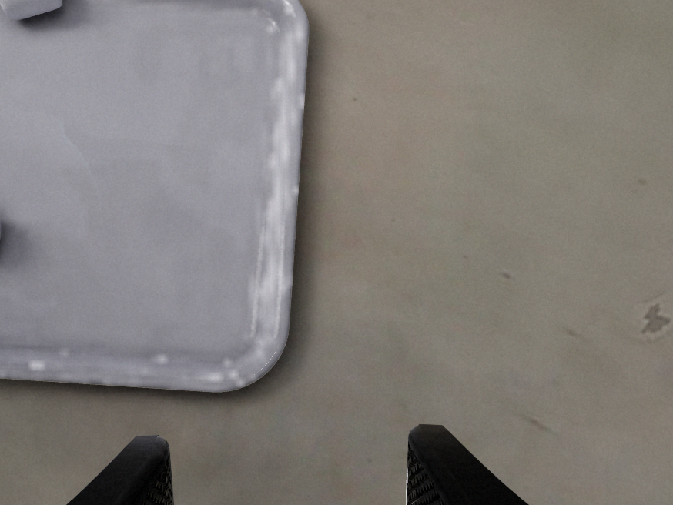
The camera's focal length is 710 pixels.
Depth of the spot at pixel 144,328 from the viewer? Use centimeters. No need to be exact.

roughly 28 cm

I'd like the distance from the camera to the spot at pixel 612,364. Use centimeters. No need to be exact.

roughly 29 cm

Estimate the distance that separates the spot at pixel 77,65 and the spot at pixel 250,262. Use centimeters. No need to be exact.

roughly 12 cm

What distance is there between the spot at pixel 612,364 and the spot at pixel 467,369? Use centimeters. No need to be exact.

roughly 6 cm

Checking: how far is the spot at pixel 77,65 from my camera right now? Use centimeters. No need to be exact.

roughly 32 cm

